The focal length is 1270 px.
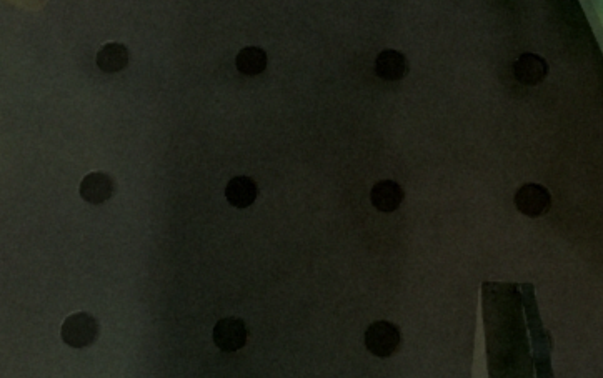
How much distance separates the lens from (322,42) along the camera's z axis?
233mm

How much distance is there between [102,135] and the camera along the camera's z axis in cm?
23.0

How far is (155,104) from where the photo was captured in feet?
0.758

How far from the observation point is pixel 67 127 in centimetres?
23.0

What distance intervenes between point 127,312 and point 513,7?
0.292ft

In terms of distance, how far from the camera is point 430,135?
8.91 inches

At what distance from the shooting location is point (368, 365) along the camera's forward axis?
0.700 ft

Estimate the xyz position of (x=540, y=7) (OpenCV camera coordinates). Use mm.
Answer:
(44, -34, 234)

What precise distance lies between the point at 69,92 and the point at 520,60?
82 mm

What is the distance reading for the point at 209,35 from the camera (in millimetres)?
235

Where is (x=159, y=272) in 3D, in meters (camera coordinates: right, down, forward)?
(-0.024, 0.014, 0.221)

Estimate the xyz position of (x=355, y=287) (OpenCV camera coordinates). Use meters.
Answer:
(0.009, 0.017, 0.218)

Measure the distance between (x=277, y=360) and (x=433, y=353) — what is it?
26 mm

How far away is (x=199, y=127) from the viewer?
9.02 inches

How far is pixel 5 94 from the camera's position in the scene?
0.233 metres
